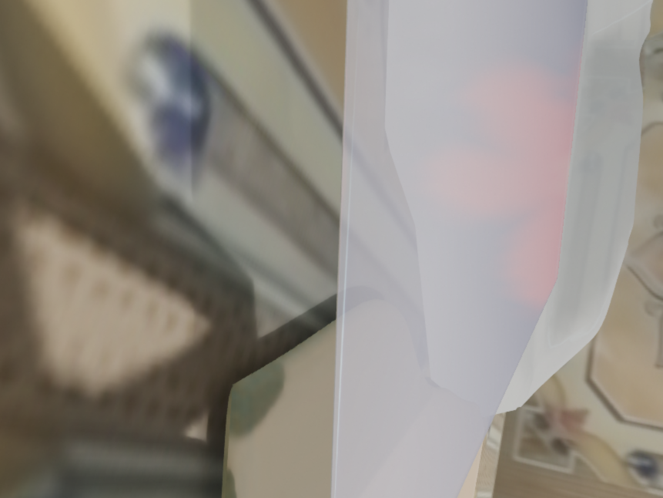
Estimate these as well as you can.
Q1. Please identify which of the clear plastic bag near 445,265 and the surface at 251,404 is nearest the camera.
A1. The surface at 251,404.

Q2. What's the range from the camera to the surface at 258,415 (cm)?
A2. Approx. 11.1 cm.

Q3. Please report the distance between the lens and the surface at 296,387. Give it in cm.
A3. Approx. 12.4 cm.

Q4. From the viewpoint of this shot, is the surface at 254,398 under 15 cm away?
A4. Yes.

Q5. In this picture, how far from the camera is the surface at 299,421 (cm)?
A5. Approx. 12.7 cm.

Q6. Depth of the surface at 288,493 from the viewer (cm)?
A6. Approx. 12.6 cm.

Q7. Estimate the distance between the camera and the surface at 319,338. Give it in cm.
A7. Approx. 13.5 cm.

